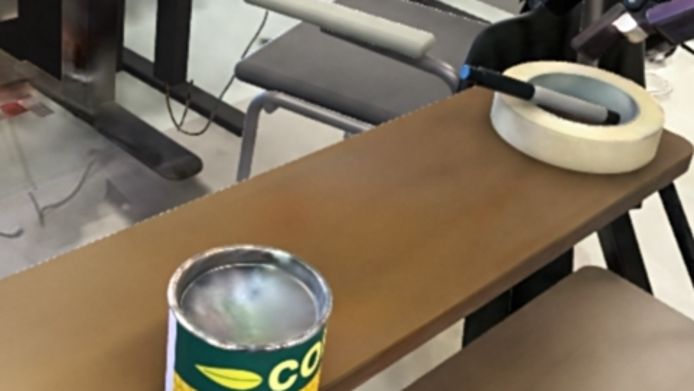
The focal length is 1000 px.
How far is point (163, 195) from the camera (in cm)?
203.7
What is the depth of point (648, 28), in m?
0.58
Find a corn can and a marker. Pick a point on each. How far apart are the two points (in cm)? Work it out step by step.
Corn can: at (258, 388), depth ~ 38.5 cm
Marker: at (586, 113), depth ~ 67.5 cm
Offset in the image plane ~ 22.4 cm
Depth offset = 67.5 - 38.5 = 29.0 cm
Straight-line distance = sqrt(offset in the image plane**2 + depth offset**2) = sqrt(22.4**2 + 29.0**2) = 36.6 cm
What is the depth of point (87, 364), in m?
0.43
